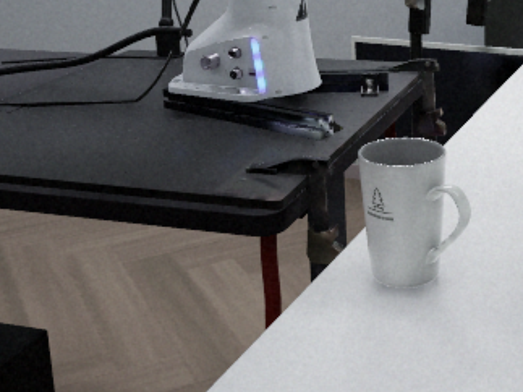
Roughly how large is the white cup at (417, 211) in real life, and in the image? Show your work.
Real span ≈ 14.3 cm
Edges: (409, 137), (425, 284)
Span in pixels = √((425 - 409)² + (284 - 137)²) = 148 px
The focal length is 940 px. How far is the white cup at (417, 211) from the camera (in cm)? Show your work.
Distance from the camera = focal length · real span / span in pixels = 940 · 14.3 / 148 = 90.8 cm
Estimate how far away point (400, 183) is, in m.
0.861
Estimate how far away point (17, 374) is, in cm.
146.5
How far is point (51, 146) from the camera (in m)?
1.232
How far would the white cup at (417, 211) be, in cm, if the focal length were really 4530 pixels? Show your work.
Distance from the camera = focal length · real span / span in pixels = 4530 · 14.3 / 148 = 437.7 cm
